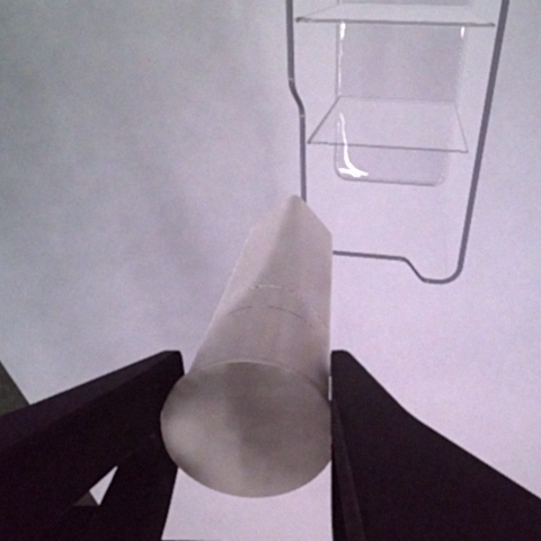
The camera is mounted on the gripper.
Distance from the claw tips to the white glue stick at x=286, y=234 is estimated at four centimetres.
